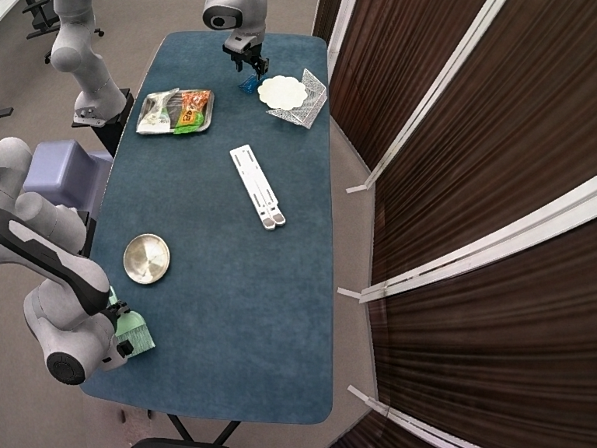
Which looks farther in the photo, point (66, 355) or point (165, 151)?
point (165, 151)

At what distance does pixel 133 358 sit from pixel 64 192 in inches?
23.12

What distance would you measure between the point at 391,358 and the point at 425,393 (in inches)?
11.26

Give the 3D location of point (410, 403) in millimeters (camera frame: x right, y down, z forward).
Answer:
(424, 677, 950)

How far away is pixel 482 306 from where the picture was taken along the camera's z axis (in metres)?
0.625

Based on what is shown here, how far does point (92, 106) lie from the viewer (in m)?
0.799

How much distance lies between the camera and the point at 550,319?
0.414 meters

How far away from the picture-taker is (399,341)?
3.514ft

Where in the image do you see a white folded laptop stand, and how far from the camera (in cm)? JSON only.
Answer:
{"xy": [249, 175], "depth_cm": 85.9}

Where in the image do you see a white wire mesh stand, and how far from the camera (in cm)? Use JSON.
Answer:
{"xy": [317, 97], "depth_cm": 101.2}

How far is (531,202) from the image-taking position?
19.58 inches

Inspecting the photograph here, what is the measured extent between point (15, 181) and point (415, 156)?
1.294m

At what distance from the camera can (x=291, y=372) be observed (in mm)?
708

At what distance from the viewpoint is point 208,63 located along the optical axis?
1019 mm

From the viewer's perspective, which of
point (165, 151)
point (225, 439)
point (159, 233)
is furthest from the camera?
point (225, 439)

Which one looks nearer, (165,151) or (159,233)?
(159,233)

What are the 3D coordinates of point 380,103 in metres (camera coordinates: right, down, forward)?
(0.386, -0.569, 1.312)

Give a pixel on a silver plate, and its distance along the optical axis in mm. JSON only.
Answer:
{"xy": [140, 267], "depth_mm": 744}

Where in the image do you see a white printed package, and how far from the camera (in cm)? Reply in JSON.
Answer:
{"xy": [152, 123], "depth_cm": 86.5}

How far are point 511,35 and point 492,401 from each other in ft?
3.047

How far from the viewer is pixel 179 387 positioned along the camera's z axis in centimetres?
65.6

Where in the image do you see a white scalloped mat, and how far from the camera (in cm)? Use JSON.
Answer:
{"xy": [290, 93], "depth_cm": 100.0}
